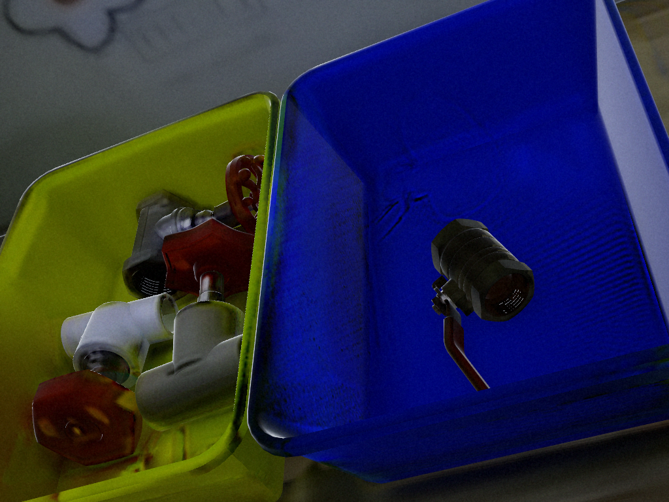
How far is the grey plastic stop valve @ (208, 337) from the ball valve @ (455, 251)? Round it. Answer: Around 13 cm, point to point.
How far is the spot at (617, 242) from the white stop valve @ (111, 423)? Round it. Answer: Around 27 cm, point to point.
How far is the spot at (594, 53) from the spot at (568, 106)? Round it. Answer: Around 4 cm, point to point.
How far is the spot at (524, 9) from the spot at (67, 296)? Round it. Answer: Around 32 cm, point to point.
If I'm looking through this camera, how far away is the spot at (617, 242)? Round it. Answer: 44 cm, roughly.
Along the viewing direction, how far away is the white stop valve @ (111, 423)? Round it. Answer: Close to 46 cm.
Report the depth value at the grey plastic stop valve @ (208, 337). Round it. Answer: I'd say 46 cm.
